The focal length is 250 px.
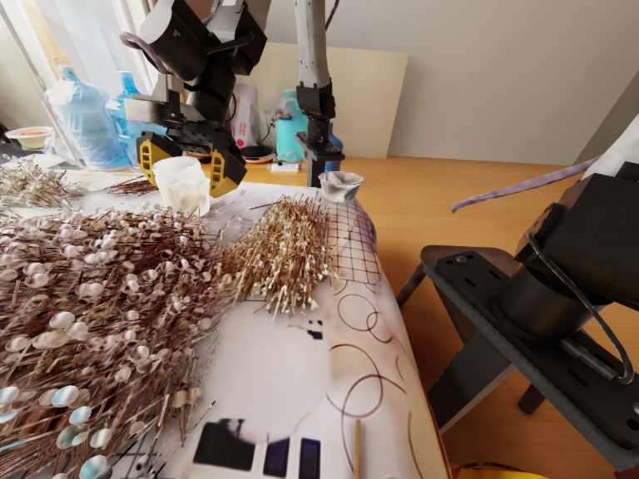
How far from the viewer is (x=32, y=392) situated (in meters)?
0.141

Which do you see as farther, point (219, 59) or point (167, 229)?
point (219, 59)

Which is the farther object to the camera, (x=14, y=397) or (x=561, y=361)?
(x=561, y=361)

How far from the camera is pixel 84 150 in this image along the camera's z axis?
135.4 cm

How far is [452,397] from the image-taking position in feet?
1.116

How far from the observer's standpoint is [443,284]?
11.64 inches

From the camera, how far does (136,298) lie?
0.194 m

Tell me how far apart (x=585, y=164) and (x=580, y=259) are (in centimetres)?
9.3

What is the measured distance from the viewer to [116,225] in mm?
261

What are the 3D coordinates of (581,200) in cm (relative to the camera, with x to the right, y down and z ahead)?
(17.0, -2.5, 15.9)

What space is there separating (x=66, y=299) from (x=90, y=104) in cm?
161.8

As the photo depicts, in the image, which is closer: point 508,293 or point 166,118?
point 508,293

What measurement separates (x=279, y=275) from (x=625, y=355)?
284mm

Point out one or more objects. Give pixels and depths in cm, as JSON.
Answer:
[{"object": "small dried branches", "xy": [22, 199], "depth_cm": 37.2}, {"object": "water jug", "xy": [71, 107], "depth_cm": 122.1}]

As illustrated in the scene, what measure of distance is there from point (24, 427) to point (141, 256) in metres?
0.134

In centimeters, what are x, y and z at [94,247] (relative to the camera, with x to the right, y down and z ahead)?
(-19.8, 0.7, 21.5)

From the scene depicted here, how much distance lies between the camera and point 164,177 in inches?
13.04

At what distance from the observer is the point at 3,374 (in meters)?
0.162
